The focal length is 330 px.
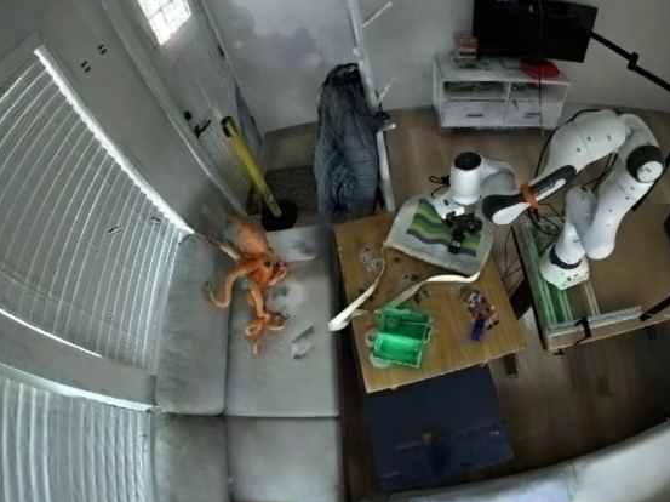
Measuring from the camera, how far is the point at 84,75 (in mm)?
978

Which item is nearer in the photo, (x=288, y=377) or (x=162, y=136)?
(x=288, y=377)

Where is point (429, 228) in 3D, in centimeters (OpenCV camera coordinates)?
(32.5, -7.9, 109.8)

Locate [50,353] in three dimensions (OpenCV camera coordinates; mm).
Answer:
(-1000, 328, 799)

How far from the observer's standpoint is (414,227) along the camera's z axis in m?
1.111

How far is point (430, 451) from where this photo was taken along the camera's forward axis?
46.11 inches

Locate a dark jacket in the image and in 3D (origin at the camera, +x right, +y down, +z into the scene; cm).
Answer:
(338,149), at (0.7, -35.0, 110.3)

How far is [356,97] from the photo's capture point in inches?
36.98

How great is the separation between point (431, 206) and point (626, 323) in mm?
962

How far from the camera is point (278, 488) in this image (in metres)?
1.219

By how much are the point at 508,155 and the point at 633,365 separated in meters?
1.892

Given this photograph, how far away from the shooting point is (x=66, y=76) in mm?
881

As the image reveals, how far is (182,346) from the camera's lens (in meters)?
1.309

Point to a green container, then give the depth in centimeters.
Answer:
(395, 351), 91.9 centimeters

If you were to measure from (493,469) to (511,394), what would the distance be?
0.453m

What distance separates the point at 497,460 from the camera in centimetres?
107.2

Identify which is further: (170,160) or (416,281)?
(170,160)

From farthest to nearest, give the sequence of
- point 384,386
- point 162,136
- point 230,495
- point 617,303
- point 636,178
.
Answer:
point 162,136, point 230,495, point 617,303, point 384,386, point 636,178

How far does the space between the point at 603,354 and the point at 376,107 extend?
194.6 centimetres
